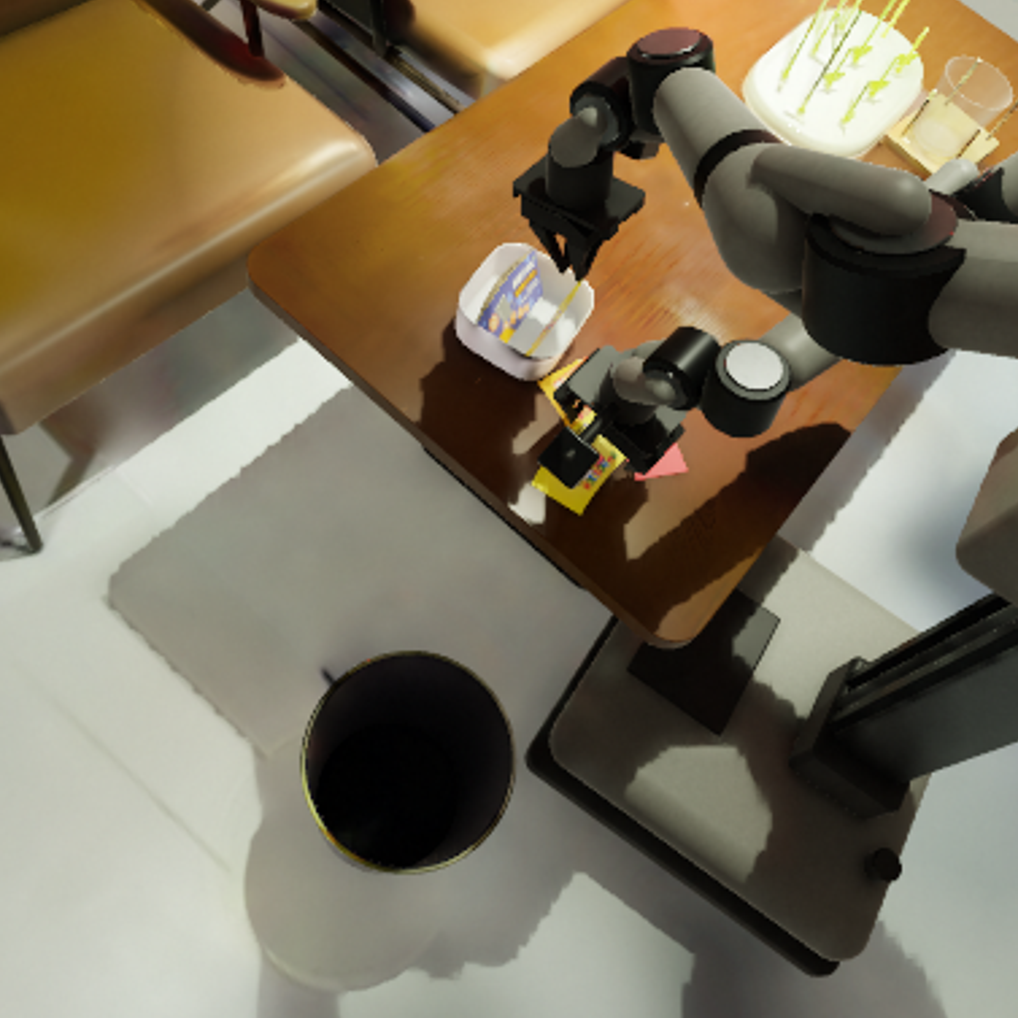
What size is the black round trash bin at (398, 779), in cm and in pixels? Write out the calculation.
Actual span ~ 25.0 cm
Edge pixels: (407, 650), (407, 874)
Span in the image = 874 - 650 = 224 px
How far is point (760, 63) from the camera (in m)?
1.397
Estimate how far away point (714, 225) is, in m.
0.603
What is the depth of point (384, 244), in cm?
112.3
